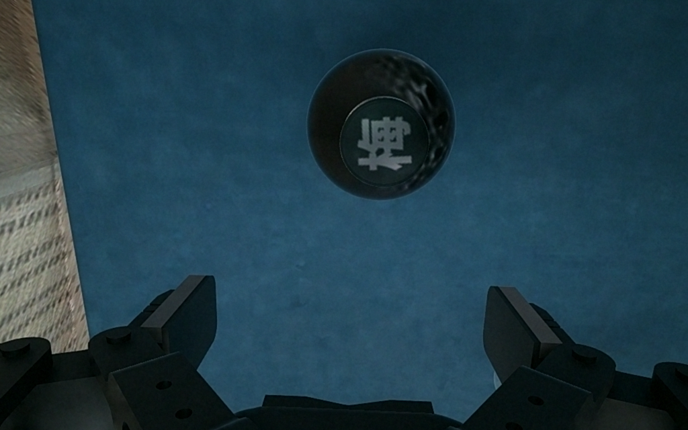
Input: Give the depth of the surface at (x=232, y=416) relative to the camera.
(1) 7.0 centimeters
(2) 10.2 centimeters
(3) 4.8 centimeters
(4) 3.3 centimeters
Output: 1
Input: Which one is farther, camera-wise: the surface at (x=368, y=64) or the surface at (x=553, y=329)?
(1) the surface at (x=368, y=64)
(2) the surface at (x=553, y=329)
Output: 1
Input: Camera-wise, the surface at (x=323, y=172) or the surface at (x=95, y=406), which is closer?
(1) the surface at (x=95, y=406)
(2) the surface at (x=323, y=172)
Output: 1
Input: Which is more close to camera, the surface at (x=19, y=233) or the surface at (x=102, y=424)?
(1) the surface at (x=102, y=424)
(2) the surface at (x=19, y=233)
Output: 1
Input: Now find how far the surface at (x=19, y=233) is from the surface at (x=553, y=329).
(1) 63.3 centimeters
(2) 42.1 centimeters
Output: 2
